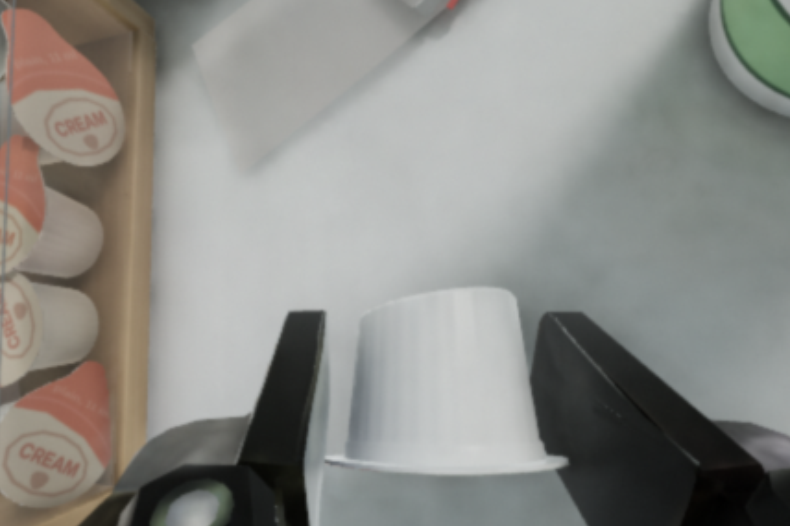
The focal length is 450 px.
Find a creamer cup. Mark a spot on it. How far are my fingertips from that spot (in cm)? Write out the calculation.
Where the fingertips would meet: pixel (432, 359), depth ≈ 8.1 cm
Creamer cup: pixel (466, 366), depth ≈ 6.2 cm
Ahead = object depth - fingertip depth = 6.2 - 8.1 = -1.9 cm
Right of the fingertips ≈ 0.2 cm
Down from the fingertips ≈ -0.1 cm
Distance = √(ahead² + right² + down²) = √((-1.9)² + 0.2² + (-0.1)²) = 1.9 cm
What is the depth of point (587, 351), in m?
0.063
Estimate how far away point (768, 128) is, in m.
0.107
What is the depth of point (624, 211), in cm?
11.5
